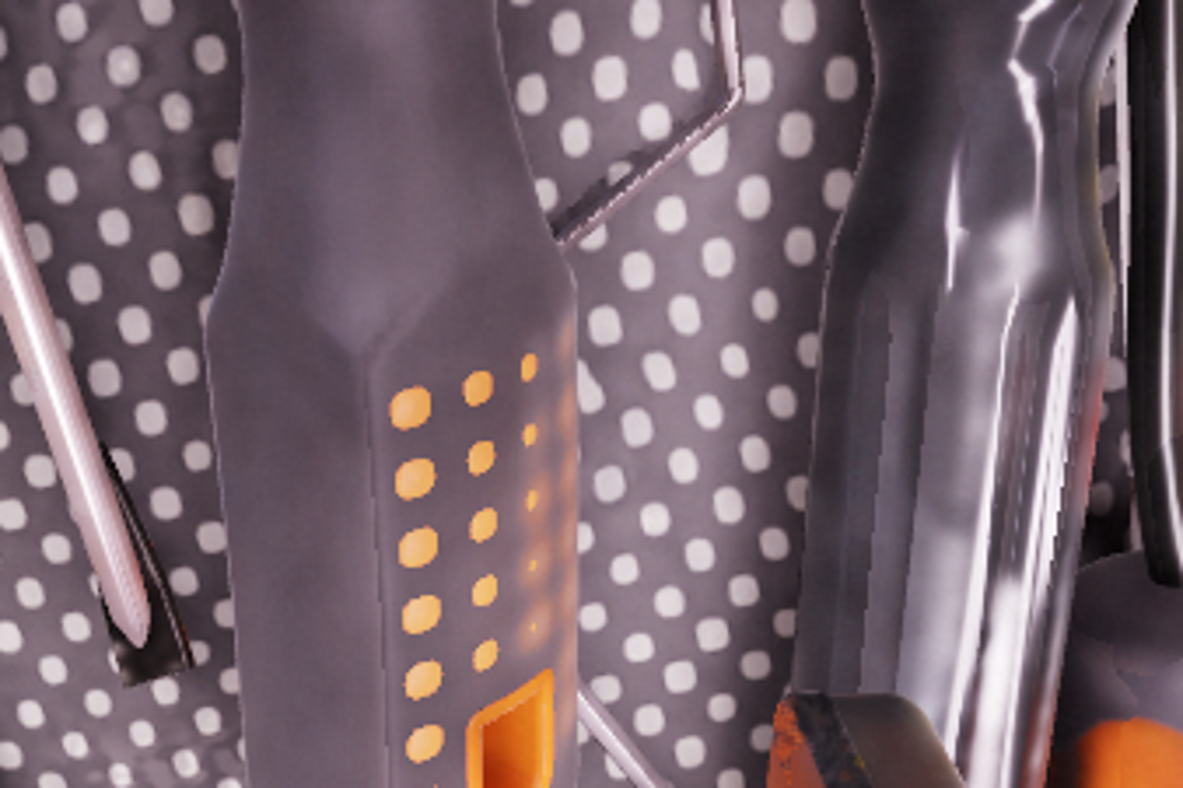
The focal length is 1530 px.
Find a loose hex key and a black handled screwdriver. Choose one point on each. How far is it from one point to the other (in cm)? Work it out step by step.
Loose hex key: at (733, 85), depth ≈ 13.4 cm
Black handled screwdriver: at (978, 502), depth ≈ 12.6 cm
Gap in the image plane ≈ 4.0 cm
Depth gap = 13.4 - 12.6 = 0.8 cm
Distance = √(gap in the image plane² + depth gap²) = √(4.0² + 0.8²) = 4.1 cm
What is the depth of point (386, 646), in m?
0.123
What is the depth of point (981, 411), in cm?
12.3
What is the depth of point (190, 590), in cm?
15.6
